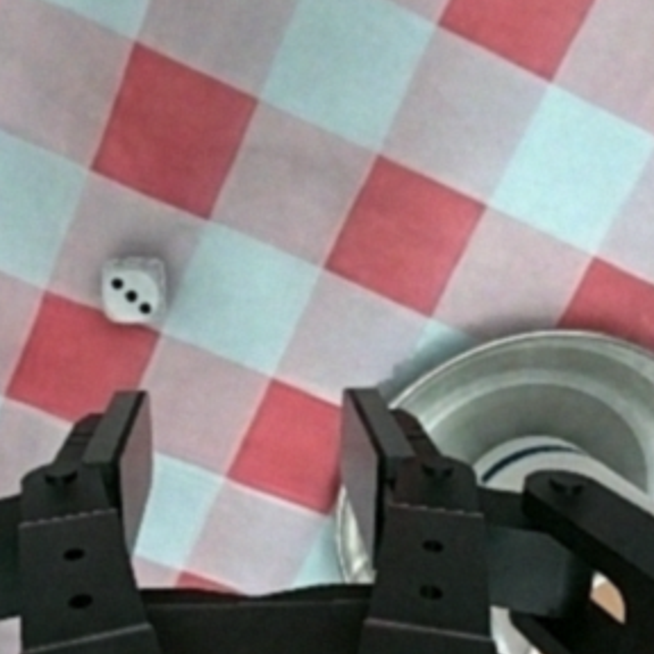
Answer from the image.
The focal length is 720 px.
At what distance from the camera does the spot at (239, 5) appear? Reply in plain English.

Maybe 8.4 inches.

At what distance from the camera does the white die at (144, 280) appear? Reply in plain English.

Maybe 8.4 inches.

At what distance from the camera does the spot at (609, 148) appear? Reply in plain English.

Maybe 9.4 inches.

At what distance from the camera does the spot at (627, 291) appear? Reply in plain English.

Maybe 10.0 inches.

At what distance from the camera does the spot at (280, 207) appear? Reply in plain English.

Maybe 9.1 inches.

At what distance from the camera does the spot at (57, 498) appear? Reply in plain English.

Maybe 4.0 inches.

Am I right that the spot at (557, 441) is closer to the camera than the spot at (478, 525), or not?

no

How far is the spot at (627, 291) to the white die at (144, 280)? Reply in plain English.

roughly 6.3 inches

